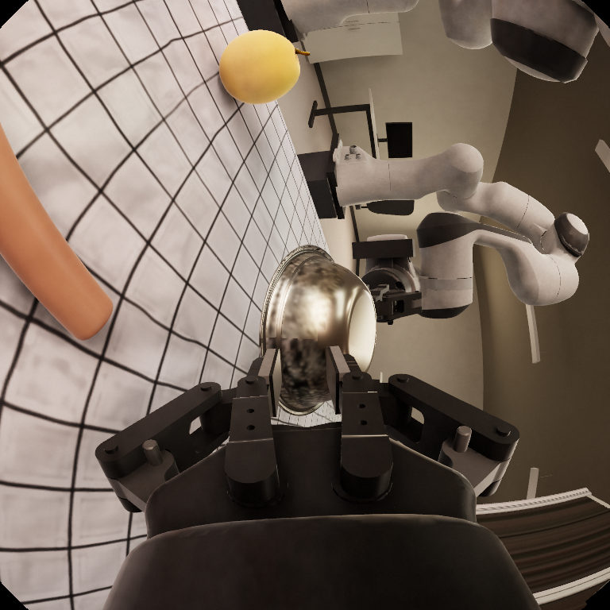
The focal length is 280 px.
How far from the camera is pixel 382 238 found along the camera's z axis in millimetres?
410

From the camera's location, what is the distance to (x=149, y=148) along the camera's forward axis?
0.145 m

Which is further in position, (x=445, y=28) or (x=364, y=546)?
(x=445, y=28)

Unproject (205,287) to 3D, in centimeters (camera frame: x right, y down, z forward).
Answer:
(-8.0, -1.4, 21.7)

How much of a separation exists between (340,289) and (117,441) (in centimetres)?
14.8

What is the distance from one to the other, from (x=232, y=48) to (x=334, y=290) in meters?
0.231

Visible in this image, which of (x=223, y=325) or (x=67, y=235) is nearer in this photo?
(x=67, y=235)

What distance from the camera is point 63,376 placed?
0.325 feet

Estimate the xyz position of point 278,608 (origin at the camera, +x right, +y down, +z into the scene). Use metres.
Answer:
(-0.002, 0.026, 0.014)

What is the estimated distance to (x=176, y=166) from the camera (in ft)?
0.565

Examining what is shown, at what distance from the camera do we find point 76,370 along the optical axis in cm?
10.7

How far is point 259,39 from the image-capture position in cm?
16.4

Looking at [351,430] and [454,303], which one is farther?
[454,303]

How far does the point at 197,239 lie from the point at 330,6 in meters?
0.485

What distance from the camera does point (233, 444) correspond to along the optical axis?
0.208 ft

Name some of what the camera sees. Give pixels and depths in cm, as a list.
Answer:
- yellow pear [252,71]: 18.1 cm
- wooden stick [48,280]: 7.6 cm

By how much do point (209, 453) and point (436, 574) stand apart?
10.1cm

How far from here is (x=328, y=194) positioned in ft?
2.289
